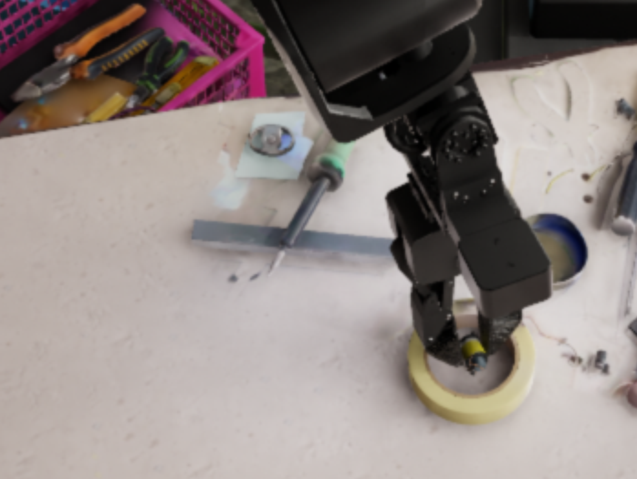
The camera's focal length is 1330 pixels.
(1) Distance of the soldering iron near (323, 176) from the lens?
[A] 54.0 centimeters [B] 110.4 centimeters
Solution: B
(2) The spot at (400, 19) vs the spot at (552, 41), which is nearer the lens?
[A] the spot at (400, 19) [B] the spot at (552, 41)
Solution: A
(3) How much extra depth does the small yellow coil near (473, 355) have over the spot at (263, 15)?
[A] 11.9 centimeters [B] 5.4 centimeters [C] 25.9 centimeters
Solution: C
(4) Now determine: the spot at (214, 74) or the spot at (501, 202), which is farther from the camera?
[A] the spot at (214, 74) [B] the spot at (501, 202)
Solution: A
